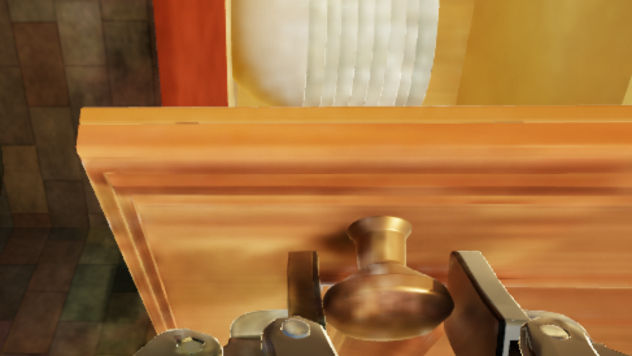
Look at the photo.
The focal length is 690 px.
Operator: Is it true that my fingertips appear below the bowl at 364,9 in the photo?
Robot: yes
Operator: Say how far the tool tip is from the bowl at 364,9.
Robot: 371 mm
